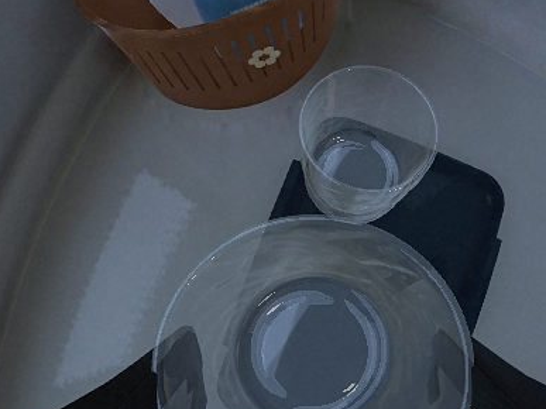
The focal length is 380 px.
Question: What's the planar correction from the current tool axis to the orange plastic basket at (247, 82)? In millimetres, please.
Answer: 42 millimetres to the left, then 47 millimetres up.

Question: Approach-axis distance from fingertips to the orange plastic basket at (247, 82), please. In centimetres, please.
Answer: 19.2 centimetres.

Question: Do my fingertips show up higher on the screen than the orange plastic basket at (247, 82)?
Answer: No.

